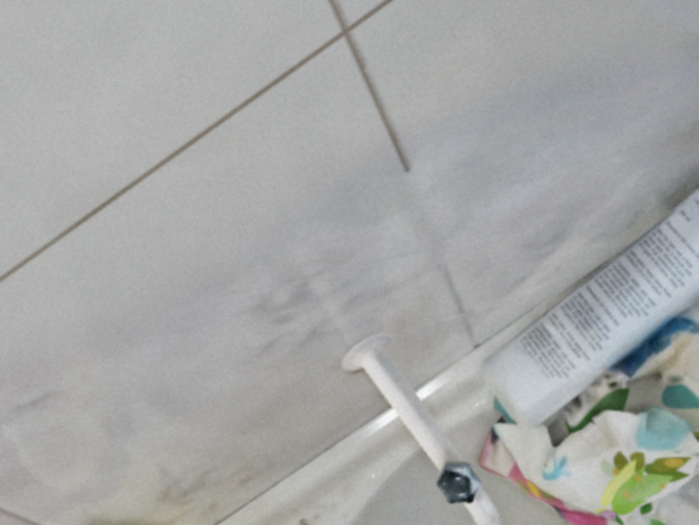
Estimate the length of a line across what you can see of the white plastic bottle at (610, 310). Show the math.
Real size ≈ 6.0 cm
Edges: (586, 280), (639, 346)
Size in the image = √((639 − 586)² + (346 − 280)²) = 85 px
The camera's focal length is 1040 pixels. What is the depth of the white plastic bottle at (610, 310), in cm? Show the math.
Distance = focal length × real size / size in the image = 1040 × 6.0 / 85 = 73.4 cm
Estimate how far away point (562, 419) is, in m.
0.787
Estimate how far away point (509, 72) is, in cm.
56.8
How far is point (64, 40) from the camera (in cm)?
41.1
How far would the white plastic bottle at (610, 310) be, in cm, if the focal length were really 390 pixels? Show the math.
Distance = focal length × real size / size in the image = 390 × 6.0 / 85 = 27.5 cm
